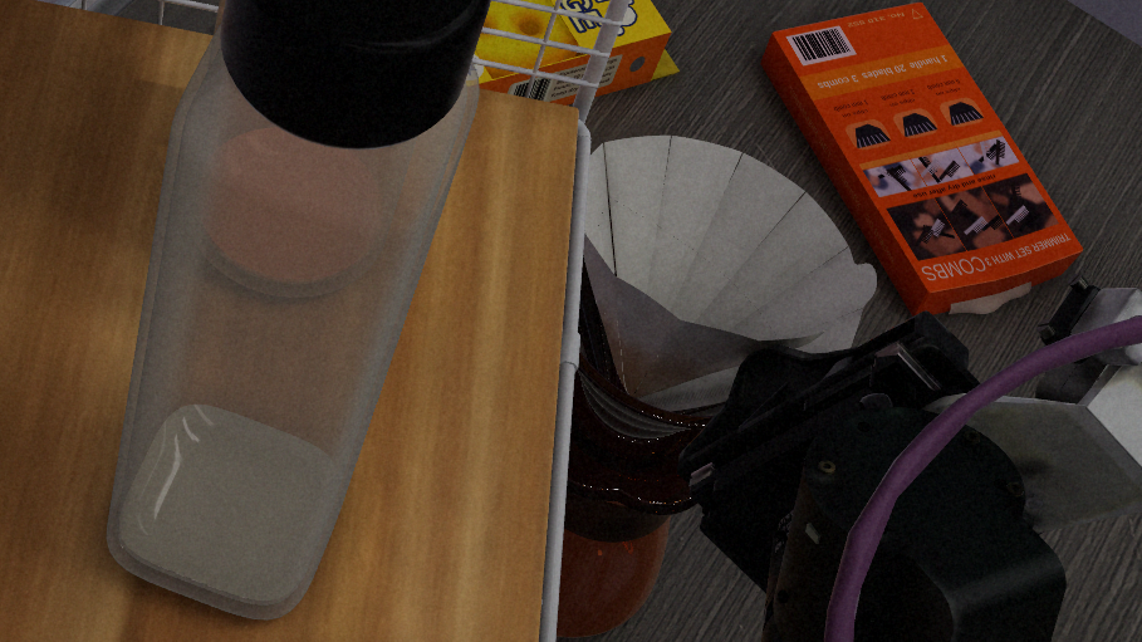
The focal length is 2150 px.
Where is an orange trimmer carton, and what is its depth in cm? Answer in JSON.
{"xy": [910, 157], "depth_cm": 112.8}
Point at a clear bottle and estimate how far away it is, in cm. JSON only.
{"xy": [207, 465], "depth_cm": 42.1}
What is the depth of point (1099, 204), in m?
1.173
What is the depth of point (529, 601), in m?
0.489
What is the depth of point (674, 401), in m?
0.828
